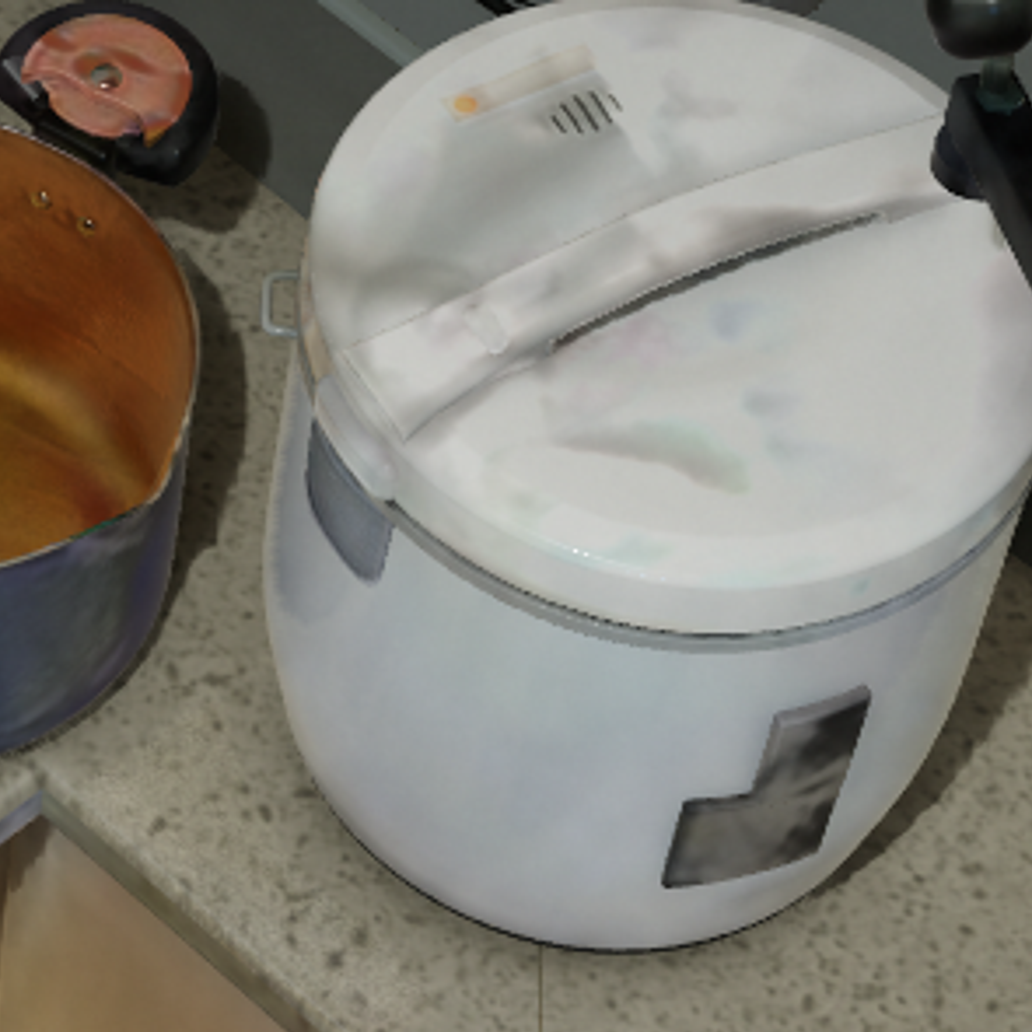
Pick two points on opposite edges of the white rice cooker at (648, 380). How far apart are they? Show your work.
True size ≈ 33.8 cm
Edge pixels: (452, 912), (786, 10)
Size in pixels = sqrt((786 - 452)^2 + (912 - 10)^2) = 962 px
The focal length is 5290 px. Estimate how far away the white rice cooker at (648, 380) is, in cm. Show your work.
Depth = focal length * true size / size in pixels = 5290 * 33.8 / 962 = 185.9 cm
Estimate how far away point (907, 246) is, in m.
1.797
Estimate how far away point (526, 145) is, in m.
1.814
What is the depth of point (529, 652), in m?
1.777
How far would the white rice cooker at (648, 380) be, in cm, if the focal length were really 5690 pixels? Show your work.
Depth = focal length * true size / size in pixels = 5690 * 33.8 / 962 = 199.9 cm
